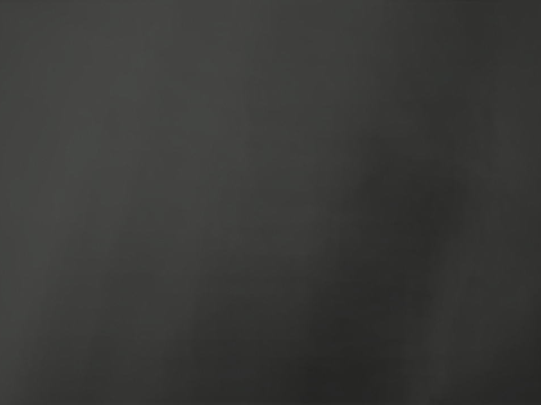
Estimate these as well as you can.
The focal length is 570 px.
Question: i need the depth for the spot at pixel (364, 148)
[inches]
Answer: 4.7 in

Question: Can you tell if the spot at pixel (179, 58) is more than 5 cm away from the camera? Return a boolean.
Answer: True

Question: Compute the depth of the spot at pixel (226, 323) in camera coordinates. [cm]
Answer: 12.1 cm

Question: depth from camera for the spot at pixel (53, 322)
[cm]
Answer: 11.8 cm

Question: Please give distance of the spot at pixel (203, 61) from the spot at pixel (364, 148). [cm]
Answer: 4.1 cm

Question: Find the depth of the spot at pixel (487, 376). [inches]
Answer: 4.5 in

